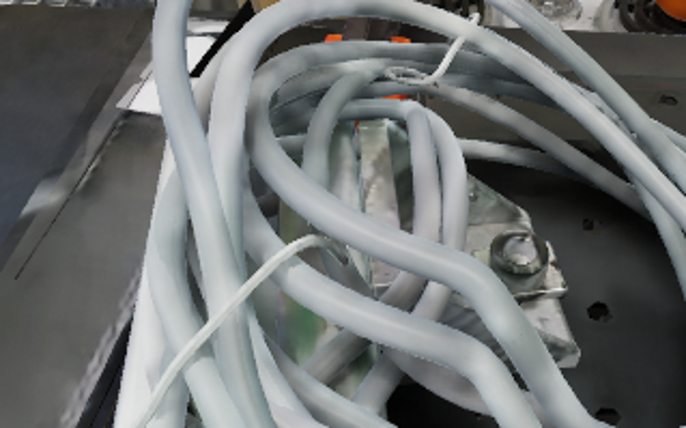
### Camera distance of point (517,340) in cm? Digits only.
6.8

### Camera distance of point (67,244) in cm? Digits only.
18.2

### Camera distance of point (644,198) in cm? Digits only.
13.4

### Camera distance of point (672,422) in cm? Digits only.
11.9

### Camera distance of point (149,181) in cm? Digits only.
19.4

